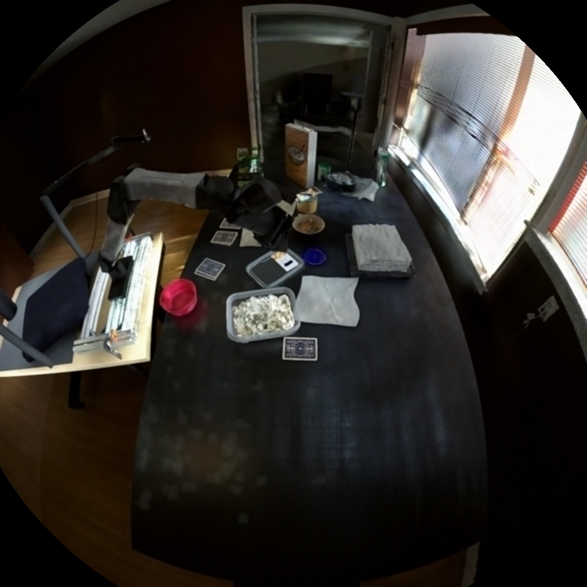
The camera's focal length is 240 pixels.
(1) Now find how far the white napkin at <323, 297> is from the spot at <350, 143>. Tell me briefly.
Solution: Estimated: 51.3 inches.
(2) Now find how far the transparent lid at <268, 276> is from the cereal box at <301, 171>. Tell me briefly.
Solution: Estimated: 24.3 inches.
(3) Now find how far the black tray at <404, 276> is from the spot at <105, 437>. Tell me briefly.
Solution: Estimated: 72.3 inches.
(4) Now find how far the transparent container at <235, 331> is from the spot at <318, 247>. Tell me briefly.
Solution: Estimated: 16.3 inches.
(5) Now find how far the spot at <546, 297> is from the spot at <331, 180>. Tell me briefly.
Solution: Estimated: 45.8 inches.
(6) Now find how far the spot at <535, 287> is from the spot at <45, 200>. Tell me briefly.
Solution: Estimated: 84.5 inches.
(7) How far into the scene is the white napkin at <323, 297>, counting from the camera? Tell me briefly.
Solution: Its depth is about 27.3 inches.
